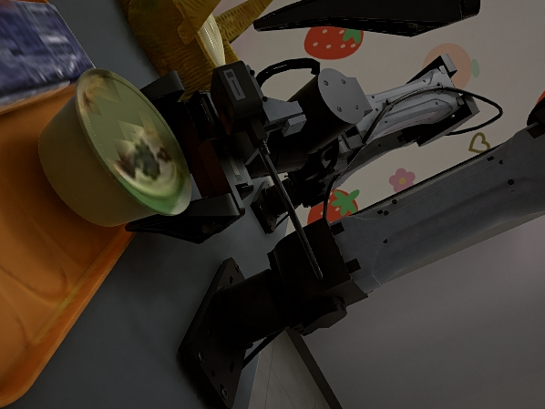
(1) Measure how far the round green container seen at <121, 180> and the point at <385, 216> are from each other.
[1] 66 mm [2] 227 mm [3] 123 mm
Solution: 2
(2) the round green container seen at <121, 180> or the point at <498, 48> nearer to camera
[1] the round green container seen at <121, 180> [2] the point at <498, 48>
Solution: 1
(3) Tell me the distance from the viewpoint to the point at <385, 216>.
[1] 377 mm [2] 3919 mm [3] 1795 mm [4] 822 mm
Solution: 1
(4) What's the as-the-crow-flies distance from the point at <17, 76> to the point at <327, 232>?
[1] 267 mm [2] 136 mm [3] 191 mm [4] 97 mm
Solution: 1
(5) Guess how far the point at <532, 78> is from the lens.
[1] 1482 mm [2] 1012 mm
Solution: 2
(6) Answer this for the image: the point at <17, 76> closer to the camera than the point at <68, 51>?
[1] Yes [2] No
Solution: 1
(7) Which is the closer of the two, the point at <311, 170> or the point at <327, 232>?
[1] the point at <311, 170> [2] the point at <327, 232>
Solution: 2
